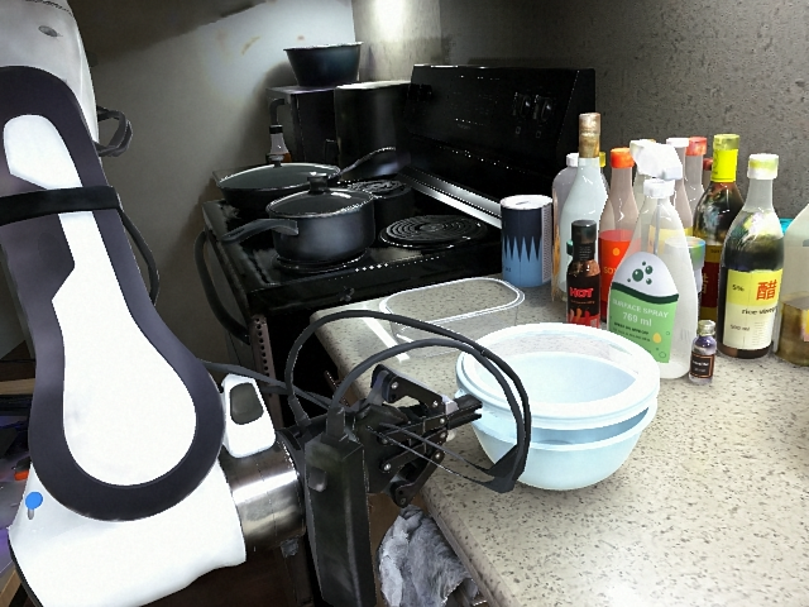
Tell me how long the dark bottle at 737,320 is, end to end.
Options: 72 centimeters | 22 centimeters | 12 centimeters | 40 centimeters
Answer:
22 centimeters
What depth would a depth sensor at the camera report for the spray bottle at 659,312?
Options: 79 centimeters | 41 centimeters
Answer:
79 centimeters
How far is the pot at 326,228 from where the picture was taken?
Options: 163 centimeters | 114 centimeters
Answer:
114 centimeters
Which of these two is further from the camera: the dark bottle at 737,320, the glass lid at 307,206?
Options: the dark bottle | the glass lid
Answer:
the glass lid
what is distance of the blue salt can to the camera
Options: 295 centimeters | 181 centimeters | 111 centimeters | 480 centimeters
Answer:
111 centimeters
